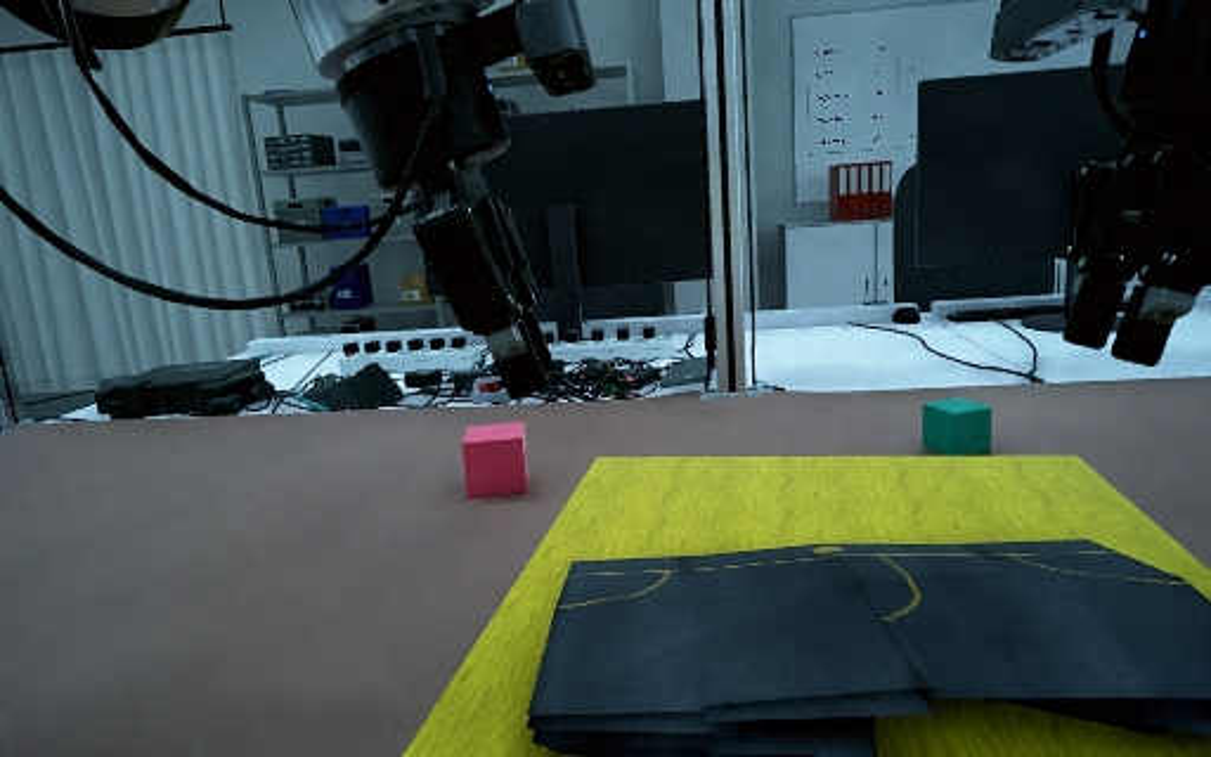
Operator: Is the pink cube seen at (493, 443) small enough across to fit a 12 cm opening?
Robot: Yep
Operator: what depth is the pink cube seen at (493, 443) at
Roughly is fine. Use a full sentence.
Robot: The pink cube seen at (493, 443) sits 81 cm from the camera.
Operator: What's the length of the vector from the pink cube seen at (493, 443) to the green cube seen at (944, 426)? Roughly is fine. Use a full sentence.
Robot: The pink cube seen at (493, 443) and the green cube seen at (944, 426) are 48 cm apart.
